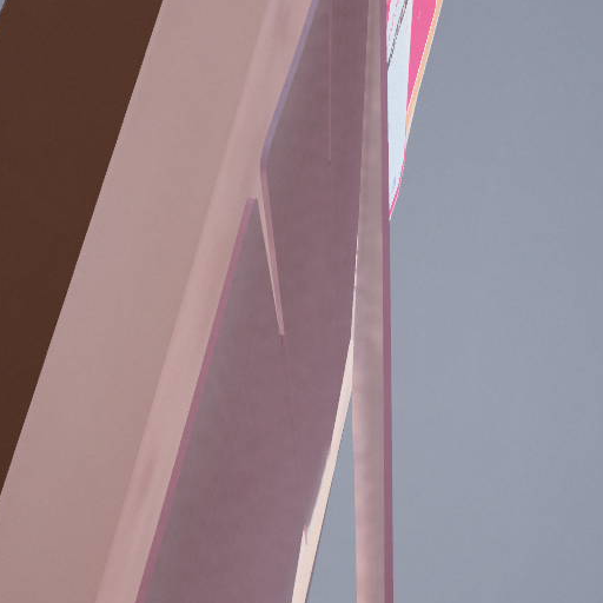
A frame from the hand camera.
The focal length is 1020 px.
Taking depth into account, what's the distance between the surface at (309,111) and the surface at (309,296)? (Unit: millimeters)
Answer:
About 85 millimetres.
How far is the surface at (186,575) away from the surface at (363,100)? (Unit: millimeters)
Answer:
About 175 millimetres.
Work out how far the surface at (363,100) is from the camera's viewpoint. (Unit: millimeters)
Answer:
About 310 millimetres.
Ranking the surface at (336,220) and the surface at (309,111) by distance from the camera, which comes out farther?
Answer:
The surface at (336,220).
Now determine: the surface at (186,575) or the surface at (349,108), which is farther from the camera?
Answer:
The surface at (349,108).
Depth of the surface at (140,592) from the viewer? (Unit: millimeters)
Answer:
About 148 millimetres.
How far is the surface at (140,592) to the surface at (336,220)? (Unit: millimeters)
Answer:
About 176 millimetres.
